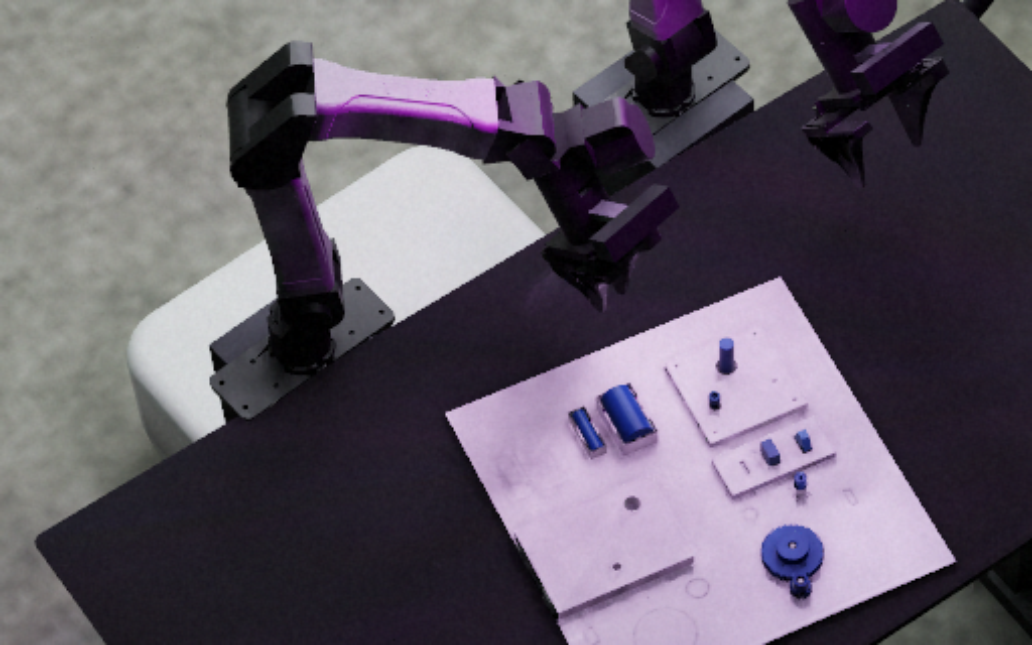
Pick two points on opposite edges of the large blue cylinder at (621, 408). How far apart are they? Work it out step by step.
Real span ≈ 6.0 cm
Endpoints: (610, 388), (638, 437)
Span in the image = √((638 − 610)² + (437 − 388)²) = 56 px
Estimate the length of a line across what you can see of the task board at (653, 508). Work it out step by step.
Real span ≈ 38.8 cm
Endpoints: (524, 564), (867, 417)
Span in the image = √((867 − 524)² + (564 − 417)²) = 373 px
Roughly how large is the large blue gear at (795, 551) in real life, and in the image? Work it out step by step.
Real span ≈ 6.3 cm
Endpoints: (762, 557), (824, 546)
Span in the image = √((824 − 762)² + (557 − 546)²) = 63 px
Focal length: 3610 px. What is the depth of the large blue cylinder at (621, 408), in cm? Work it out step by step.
Distance from the camera = focal length × real span / span in the image = 3610 × 6.0 / 56 = 386.8 cm
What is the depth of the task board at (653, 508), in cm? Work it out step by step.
Distance from the camera = focal length × real span / span in the image = 3610 × 38.8 / 373 = 375.5 cm
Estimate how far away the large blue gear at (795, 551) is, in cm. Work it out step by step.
Distance from the camera = focal length × real span / span in the image = 3610 × 6.3 / 63 = 361.0 cm
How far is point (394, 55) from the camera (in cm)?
495.5
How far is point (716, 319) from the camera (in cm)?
375.4
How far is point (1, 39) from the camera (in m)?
5.00
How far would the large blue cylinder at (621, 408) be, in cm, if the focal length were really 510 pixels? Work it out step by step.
Distance from the camera = focal length × real span / span in the image = 510 × 6.0 / 56 = 54.6 cm
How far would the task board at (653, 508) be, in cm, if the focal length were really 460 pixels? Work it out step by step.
Distance from the camera = focal length × real span / span in the image = 460 × 38.8 / 373 = 47.8 cm
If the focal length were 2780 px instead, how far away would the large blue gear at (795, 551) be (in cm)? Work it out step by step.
Distance from the camera = focal length × real span / span in the image = 2780 × 6.3 / 63 = 278.0 cm
